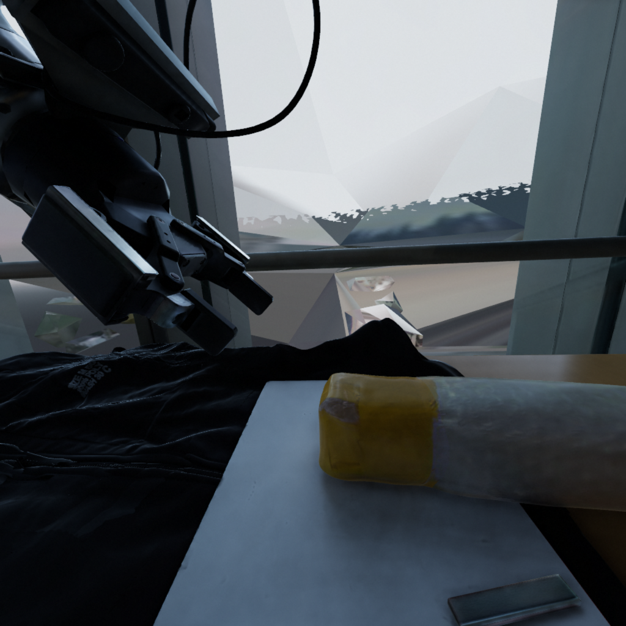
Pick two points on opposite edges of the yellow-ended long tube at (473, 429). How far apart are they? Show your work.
True size ≈ 7.9 cm
Edge pixels: (469, 496), (477, 377)
Apparent size = √((477 - 469)² + (496 - 377)²) = 119 px
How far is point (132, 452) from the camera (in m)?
0.23
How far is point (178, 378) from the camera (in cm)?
34.6
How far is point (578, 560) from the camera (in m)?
0.14
